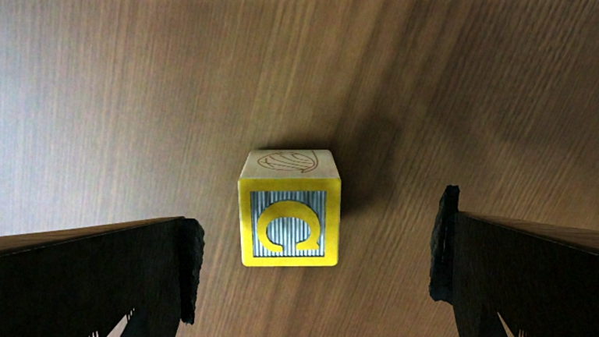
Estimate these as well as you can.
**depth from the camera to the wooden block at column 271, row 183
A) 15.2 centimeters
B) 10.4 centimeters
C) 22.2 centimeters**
B) 10.4 centimeters

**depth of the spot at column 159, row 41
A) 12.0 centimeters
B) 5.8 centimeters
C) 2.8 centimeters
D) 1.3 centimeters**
A) 12.0 centimeters

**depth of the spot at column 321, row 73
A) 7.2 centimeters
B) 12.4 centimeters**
B) 12.4 centimeters

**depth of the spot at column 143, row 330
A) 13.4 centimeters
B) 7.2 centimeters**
B) 7.2 centimeters

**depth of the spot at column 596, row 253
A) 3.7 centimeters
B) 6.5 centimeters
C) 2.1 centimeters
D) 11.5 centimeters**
A) 3.7 centimeters

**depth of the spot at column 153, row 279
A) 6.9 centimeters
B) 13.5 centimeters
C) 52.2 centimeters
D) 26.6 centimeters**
A) 6.9 centimeters

